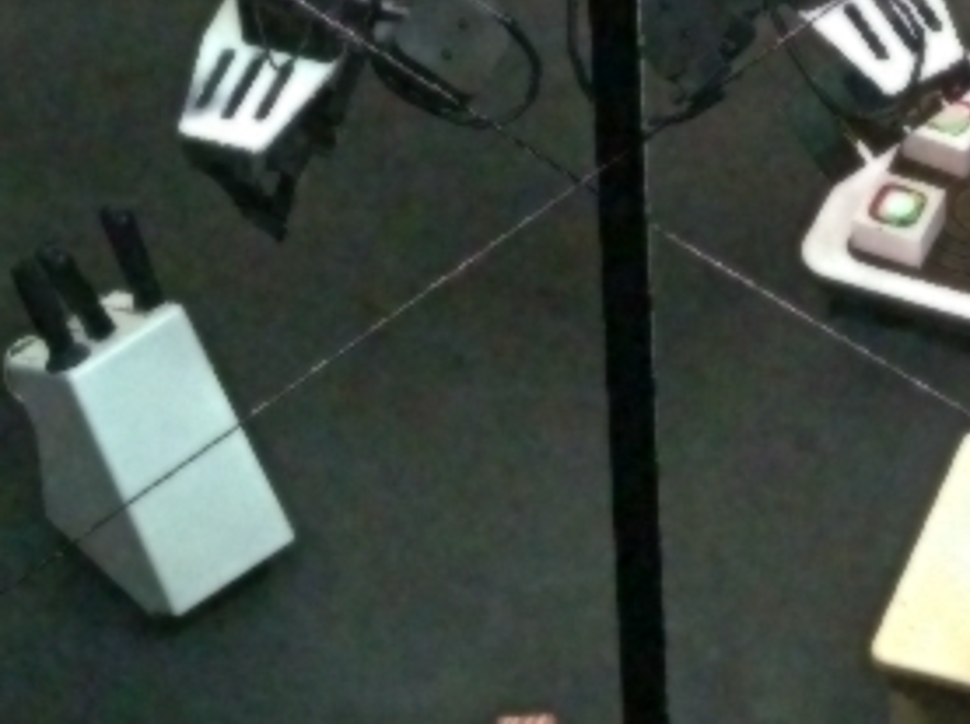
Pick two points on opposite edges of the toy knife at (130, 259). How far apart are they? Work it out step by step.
Actual size ≈ 5.4 cm
Edges: (129, 206), (133, 314)
Size in the image = √((133 − 129)² + (314 − 206)²) = 108 px
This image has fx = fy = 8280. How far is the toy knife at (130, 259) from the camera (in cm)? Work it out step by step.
Depth = focal length × actual size / size in the image = 8280 × 5.4 / 108 = 414.0 cm
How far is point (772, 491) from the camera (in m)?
4.087
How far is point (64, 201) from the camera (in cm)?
422.0
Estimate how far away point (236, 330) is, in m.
4.159
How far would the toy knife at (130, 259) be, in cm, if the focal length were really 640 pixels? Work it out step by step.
Depth = focal length × actual size / size in the image = 640 × 5.4 / 108 = 32.0 cm
